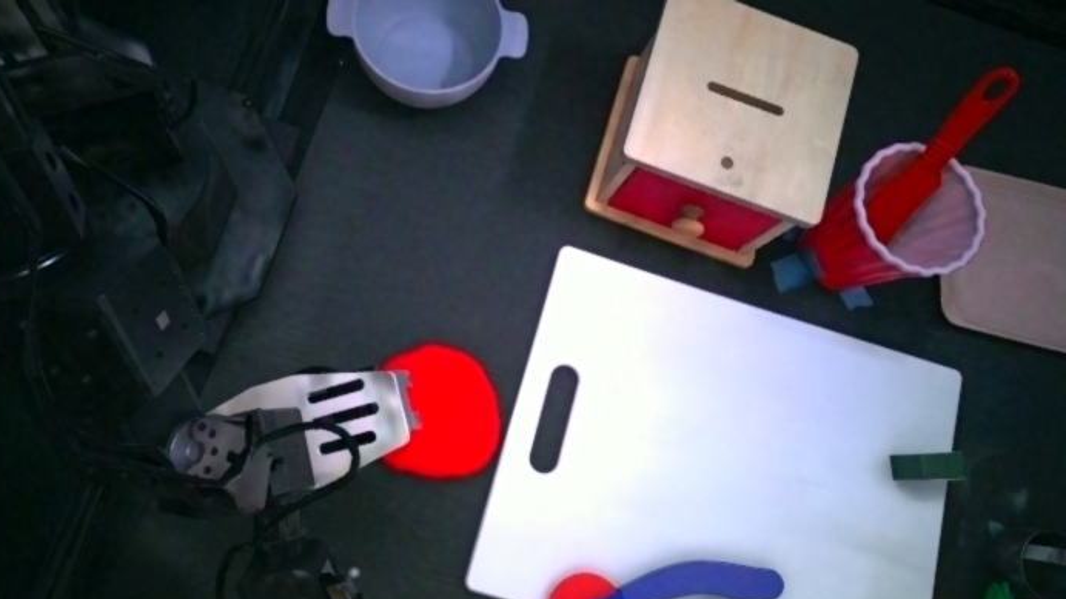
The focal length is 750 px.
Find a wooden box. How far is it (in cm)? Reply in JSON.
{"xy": [755, 110], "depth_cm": 53.5}
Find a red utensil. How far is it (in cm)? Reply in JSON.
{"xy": [878, 214], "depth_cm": 58.4}
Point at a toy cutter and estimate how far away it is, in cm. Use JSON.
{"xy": [587, 598], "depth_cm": 54.7}
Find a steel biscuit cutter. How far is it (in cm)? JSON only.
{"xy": [1054, 592], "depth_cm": 59.4}
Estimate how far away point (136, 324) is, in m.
0.252
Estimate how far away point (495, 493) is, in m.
0.561
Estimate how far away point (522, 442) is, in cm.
57.0
